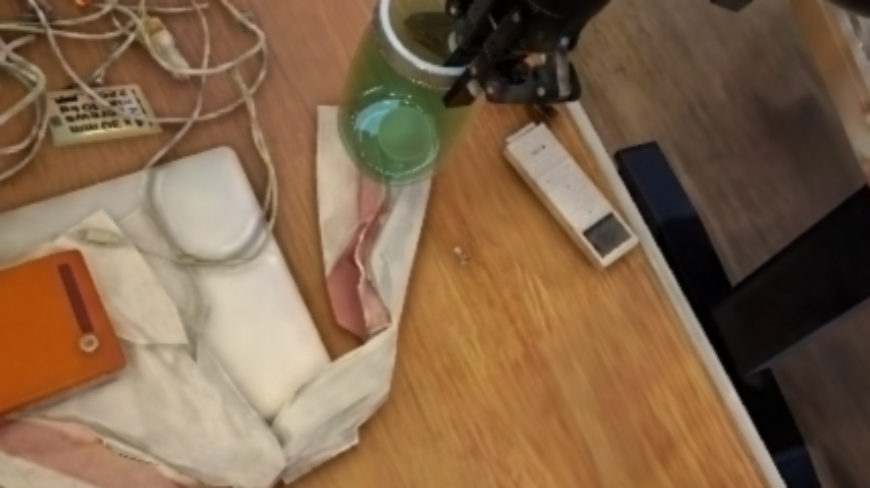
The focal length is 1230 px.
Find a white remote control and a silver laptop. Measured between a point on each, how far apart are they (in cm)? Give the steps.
White remote control: pixel (529, 143), depth ≈ 102.2 cm
Silver laptop: pixel (230, 220), depth ≈ 92.5 cm
Offset in the image plane ≈ 23.9 cm
Depth offset = 102.2 - 92.5 = 9.7 cm
Total distance = √(offset in the image plane² + depth offset²) = √(23.9² + 9.7²) = 25.8 cm
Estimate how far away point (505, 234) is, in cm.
100.0
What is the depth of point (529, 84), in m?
0.72
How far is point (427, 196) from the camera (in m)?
0.98
